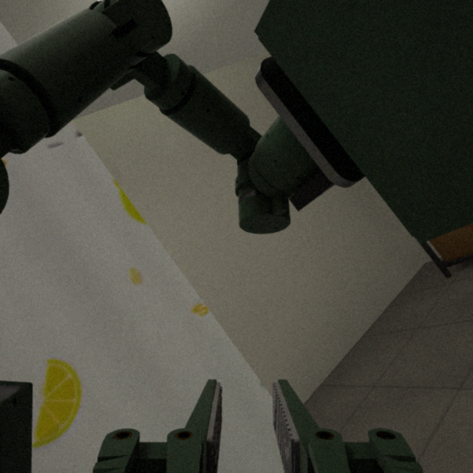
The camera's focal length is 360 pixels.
**Question:** How far are you from the spot at pixel column 258, row 154? Measure from the fingertips. Answer in inches. Just the number.
**Answer:** 16

**Question:** On which side, left or right, of the fingers is the spot at pixel column 378, row 18?
**Answer:** right

**Question:** What's the distance from the claw tips to the spot at pixel column 352, row 66? Answer in inches. Just the number.
**Answer:** 12

